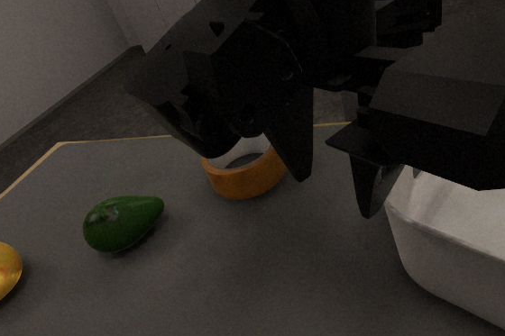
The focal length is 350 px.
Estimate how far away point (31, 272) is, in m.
0.42
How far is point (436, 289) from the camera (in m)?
0.23
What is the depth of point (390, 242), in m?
0.29
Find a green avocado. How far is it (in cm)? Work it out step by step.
Pixel: (112, 230)
Endpoints: (86, 243), (156, 196)
Span in pixels = √((156 - 86)² + (243 - 196)²) = 84 px
True span ≈ 8.8 cm
Depth = focal length × true span / span in pixels = 350 × 8.8 / 84 = 36.7 cm
